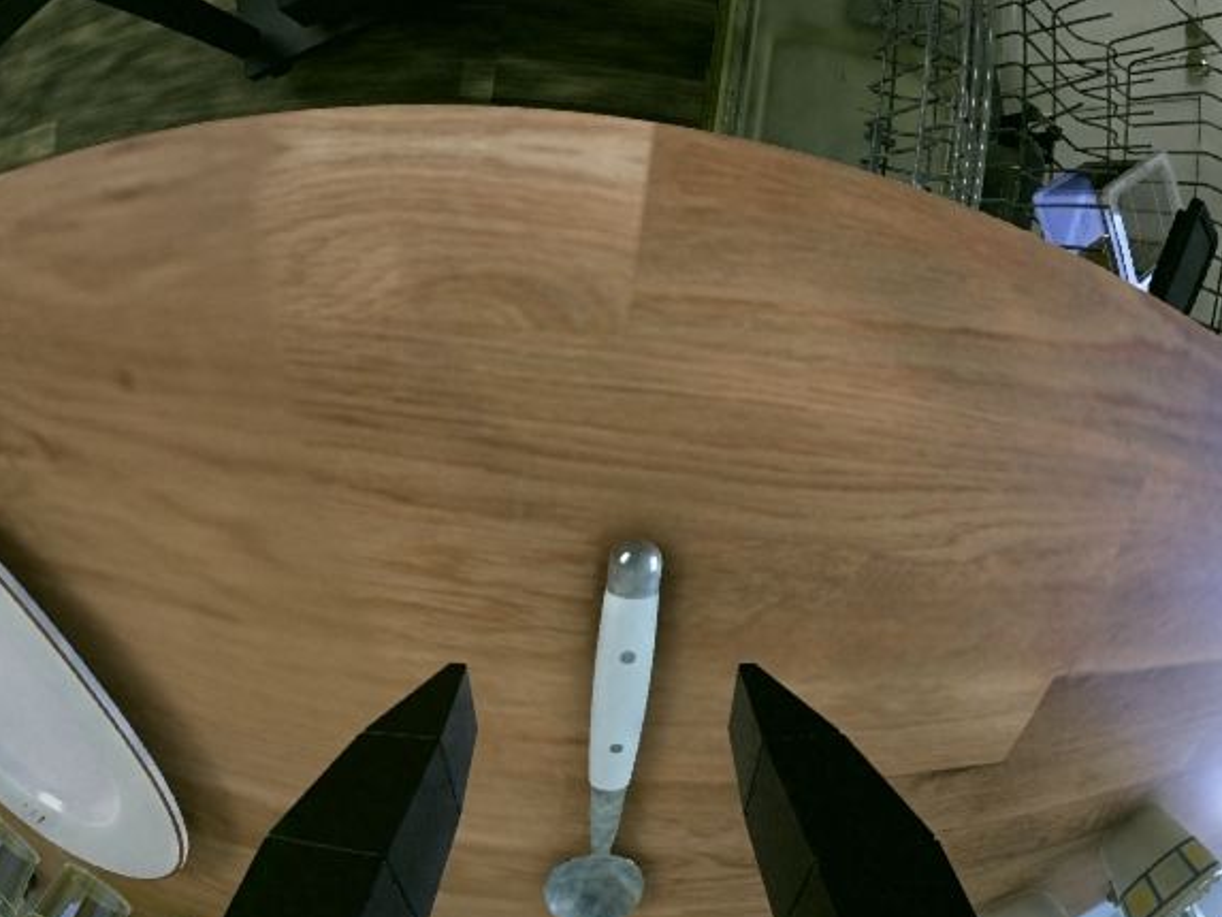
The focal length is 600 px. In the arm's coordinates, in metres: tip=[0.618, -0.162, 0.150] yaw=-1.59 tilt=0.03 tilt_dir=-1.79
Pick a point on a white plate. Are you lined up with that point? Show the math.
White plate: pixel (39, 687)
Going straight down, the gripper lands at: (597, 550)
Gap right in the image ≈ -0.261 m
Gap up in the image ≈ -0.075 m
Image right, in the arm's axes = (cos(yaw), sin(yaw)) = (cos(-1.59), sin(-1.59)) = (-0.019, -1.000)
Image up, in the arm's axes = (-sin(yaw), cos(yaw)) = (1.000, -0.019)
Move = gap right × image right + gap up × image up = -0.261 × (-0.019, -1.000) + (-0.075) × (1.000, -0.019) = (-0.070, 0.262) m
Goal = tip + move = (0.618, -0.162) + (-0.070, 0.262) = (0.548, 0.100) m
Distance to move = √((-0.070)² + 0.262²) = 0.271 m
Lined up (within 0.02 m)? 0.271 ≥ 0.02, so no
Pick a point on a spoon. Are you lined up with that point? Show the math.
Spoon: pixel (570, 896)
Going straight down, the gripper lands at: (597, 550)
Gap right in the image ≈ -0.013 m
Gap up in the image ≈ -0.168 m
Image right, in the arm's axes = (cos(yaw), sin(yaw)) = (cos(-1.59), sin(-1.59)) = (-0.019, -1.000)
Image up, in the arm's axes = (-sin(yaw), cos(yaw)) = (1.000, -0.019)
Move = gap right × image right + gap up × image up = -0.013 × (-0.019, -1.000) + (-0.168) × (1.000, -0.019) = (-0.168, 0.016) m
Goal = tip + move = (0.618, -0.162) + (-0.168, 0.016) = (0.450, -0.146) m
Distance to move = √((-0.168)² + 0.016²) = 0.169 m
Lined up (within 0.02 m)? 0.169 ≥ 0.02, so no
